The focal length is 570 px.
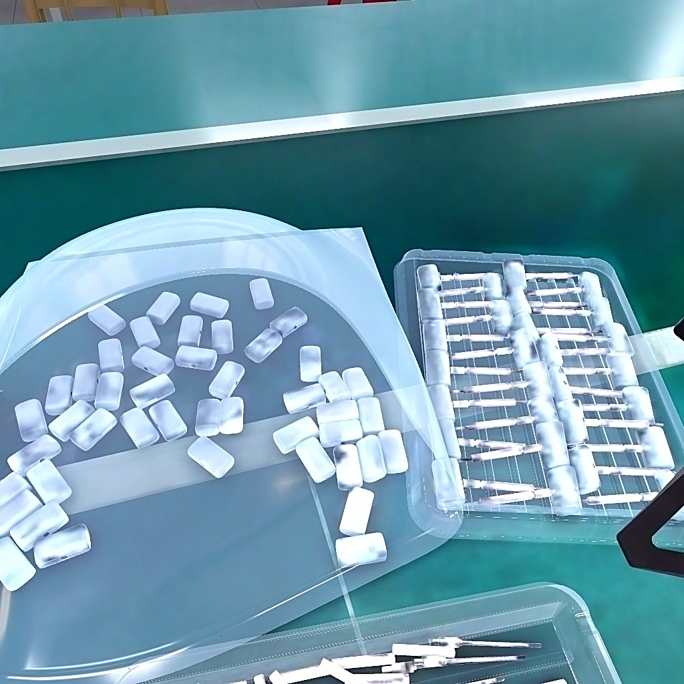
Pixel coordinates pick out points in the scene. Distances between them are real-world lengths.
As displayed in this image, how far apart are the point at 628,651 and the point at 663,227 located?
49.5cm

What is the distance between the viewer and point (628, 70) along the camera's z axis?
94.7 centimetres

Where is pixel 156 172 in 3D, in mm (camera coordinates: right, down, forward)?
(-225, -206, 696)

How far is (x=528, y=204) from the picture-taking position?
2.267 feet

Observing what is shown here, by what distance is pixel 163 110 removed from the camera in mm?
785

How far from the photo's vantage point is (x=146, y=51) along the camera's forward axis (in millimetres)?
904

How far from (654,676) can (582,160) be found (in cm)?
62.0

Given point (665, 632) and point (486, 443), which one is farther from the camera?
point (486, 443)

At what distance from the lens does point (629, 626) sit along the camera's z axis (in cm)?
37.2

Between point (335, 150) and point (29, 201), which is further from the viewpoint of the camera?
point (335, 150)

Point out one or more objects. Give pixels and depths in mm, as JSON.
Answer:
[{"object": "white rounded block", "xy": [186, 335], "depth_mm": 507}]

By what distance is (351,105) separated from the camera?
82.1 cm

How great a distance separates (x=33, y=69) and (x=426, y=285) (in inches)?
27.79

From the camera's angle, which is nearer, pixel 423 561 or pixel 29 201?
pixel 423 561

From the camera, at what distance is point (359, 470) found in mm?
422

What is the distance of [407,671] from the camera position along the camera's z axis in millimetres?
344

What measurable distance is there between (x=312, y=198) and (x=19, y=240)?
0.320 meters

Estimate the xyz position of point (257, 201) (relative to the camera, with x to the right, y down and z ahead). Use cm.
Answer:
(-9.9, -16.4, 66.8)
